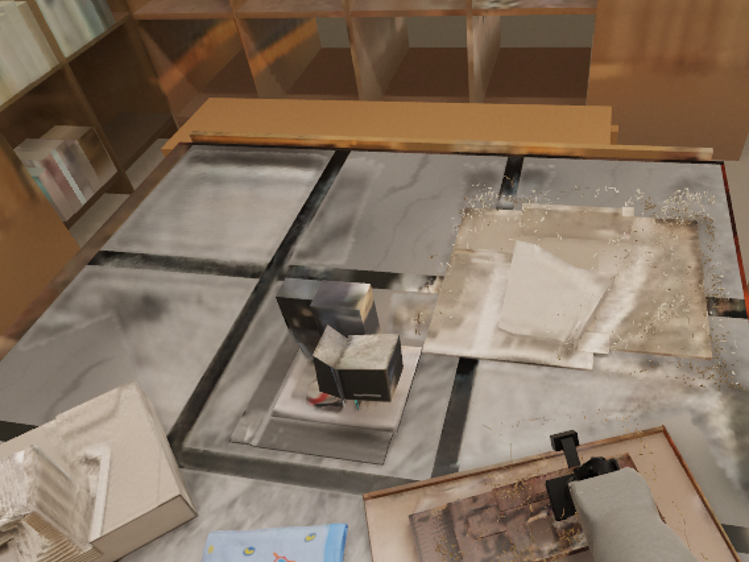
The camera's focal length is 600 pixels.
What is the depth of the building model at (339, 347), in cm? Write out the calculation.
True span: about 37.7 cm
Opposite edges: (307, 455), (359, 283)
Span in pixels = sqrt((359 - 307)^2 + (455 - 283)^2) = 180 px
Depth = focal length * true span / span in pixels = 600 * 37.7 / 180 = 125.7 cm
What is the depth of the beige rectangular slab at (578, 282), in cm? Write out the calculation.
True span: about 66.4 cm
Opposite edges: (440, 290), (702, 276)
Span in pixels = sqrt((702 - 440)^2 + (290 - 276)^2) = 262 px
Depth = focal length * true span / span in pixels = 600 * 66.4 / 262 = 152.1 cm
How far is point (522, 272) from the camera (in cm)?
146.6
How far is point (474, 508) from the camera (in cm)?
109.7
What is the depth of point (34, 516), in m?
0.964
